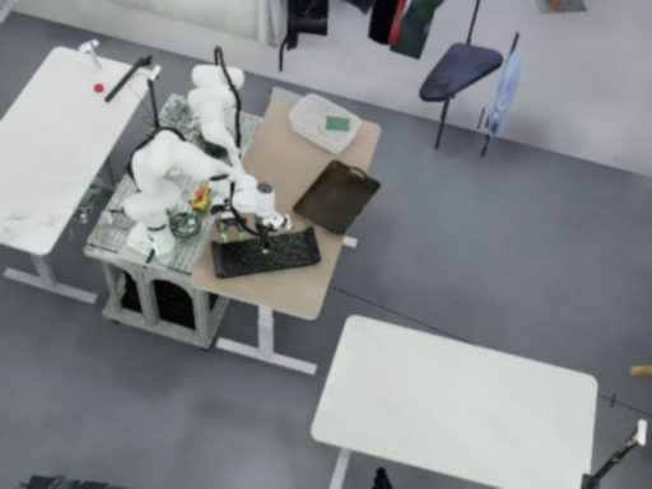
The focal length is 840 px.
Question: Hey, how wide's the dark tray?
A: 1.5 feet B: 0.9 feet C: 0.5 feet
Answer: B

Question: Would a 1.6 feet slot accommodate the clear plastic box seen at (x=335, y=143) widthwise?
A: Yes B: No
Answer: A

